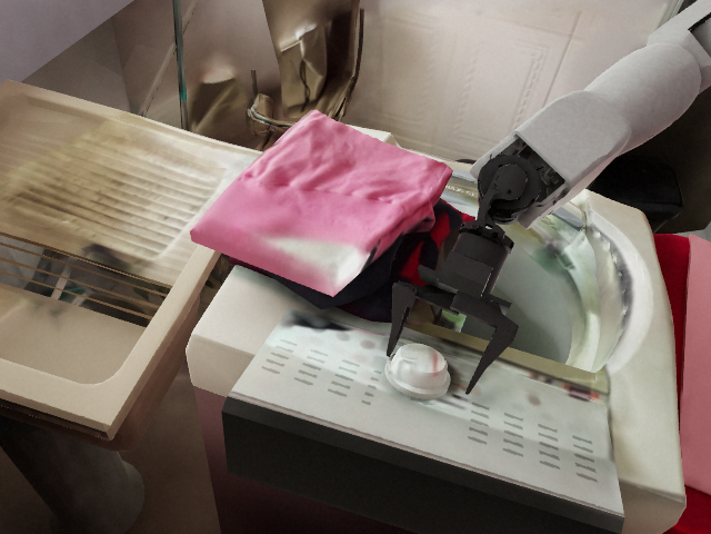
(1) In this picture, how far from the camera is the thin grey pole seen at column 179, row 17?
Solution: 1637mm
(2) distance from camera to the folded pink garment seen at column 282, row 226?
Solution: 629mm
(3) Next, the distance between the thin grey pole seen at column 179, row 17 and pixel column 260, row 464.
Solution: 1446mm
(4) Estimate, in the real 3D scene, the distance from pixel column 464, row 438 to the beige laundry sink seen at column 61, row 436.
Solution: 791mm
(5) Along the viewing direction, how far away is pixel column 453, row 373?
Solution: 634mm
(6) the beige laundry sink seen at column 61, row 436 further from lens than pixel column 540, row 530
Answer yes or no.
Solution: yes
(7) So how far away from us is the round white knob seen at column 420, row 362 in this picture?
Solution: 591mm
